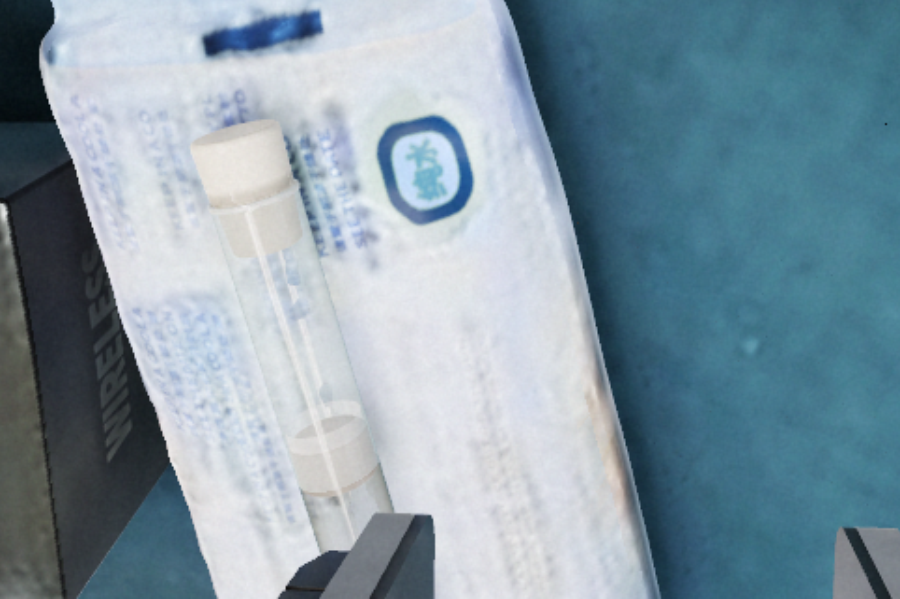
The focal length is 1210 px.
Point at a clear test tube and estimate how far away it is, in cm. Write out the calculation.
Pixel: (338, 430)
Edges: (265, 380), (349, 356)
Apparent size = sqrt((349 - 265)^2 + (380 - 356)^2) = 87 px
Real size: about 2.0 cm
Depth = focal length * real size / apparent size = 1210 * 2.0 / 87 = 27.8 cm
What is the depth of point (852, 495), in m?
0.369
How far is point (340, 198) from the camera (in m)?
0.284
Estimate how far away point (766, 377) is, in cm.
35.9
